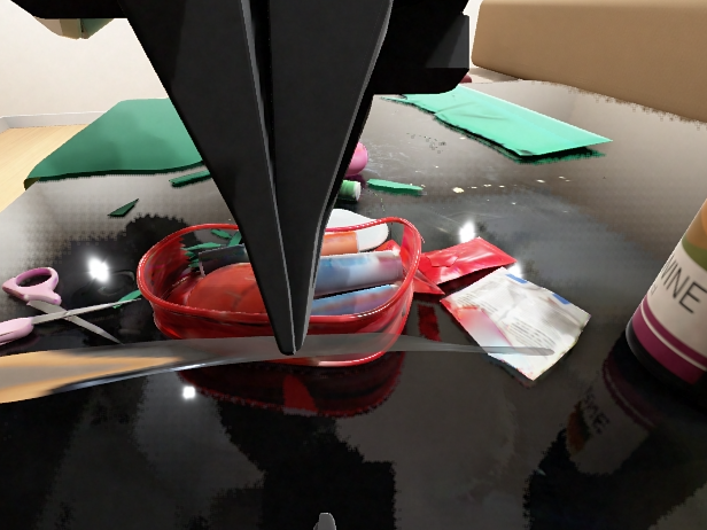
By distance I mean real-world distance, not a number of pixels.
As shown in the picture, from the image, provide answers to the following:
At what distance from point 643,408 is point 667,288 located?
0.189 ft

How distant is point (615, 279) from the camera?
24.8 centimetres

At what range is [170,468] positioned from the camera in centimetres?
14.8

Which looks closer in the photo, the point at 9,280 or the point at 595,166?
the point at 9,280

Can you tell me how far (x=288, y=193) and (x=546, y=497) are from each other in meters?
0.152

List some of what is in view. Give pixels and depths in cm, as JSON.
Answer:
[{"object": "large green fabric offcut", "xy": [487, 116], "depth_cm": 55.5}, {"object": "white thread spool", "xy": [335, 274], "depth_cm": 20.5}, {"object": "pink handled scissors", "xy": [48, 305], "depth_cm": 21.7}]

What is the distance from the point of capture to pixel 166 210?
1.055ft

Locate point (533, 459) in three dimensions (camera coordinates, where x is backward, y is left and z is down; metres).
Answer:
(-0.153, -0.074, 0.080)

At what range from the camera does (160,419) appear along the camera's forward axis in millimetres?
165

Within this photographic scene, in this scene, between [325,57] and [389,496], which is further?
[389,496]

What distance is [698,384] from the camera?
0.546 ft

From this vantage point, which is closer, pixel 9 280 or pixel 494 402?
pixel 494 402

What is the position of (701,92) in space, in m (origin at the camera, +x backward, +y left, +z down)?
(-1.129, -1.095, -0.545)

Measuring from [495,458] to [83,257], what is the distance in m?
0.293

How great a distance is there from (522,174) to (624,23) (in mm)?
1479

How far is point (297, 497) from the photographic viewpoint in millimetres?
141

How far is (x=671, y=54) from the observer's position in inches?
46.89

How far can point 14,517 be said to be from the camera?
0.134 meters
